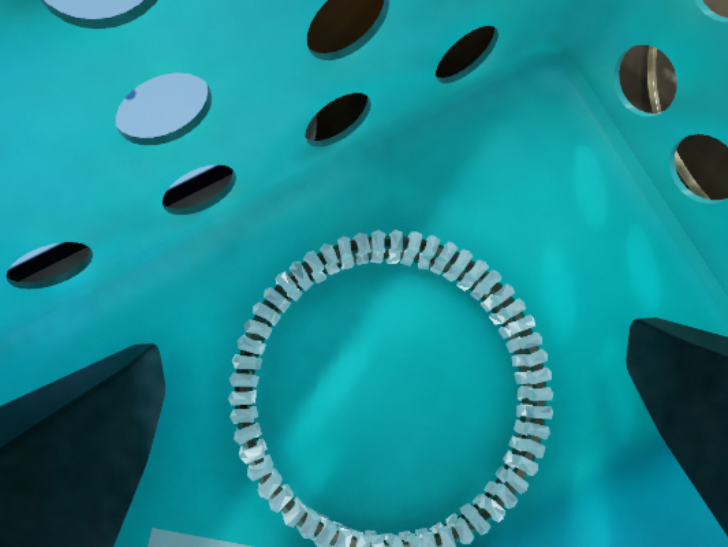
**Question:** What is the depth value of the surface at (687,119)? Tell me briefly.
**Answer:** 12.4 centimetres or so.

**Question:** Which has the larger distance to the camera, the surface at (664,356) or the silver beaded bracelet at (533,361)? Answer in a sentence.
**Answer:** I think the silver beaded bracelet at (533,361).

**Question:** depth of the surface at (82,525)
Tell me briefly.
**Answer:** Around 8.0 centimetres.

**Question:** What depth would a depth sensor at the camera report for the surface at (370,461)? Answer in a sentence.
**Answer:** That's 12.5 centimetres.

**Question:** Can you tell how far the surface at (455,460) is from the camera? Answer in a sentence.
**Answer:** The depth is 12.7 centimetres.

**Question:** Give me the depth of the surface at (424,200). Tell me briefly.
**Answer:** 13.6 centimetres.

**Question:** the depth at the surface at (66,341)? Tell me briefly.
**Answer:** 12.4 centimetres or so.

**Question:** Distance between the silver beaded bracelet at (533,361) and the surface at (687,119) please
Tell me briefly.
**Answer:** Best guess: 5.9 centimetres.

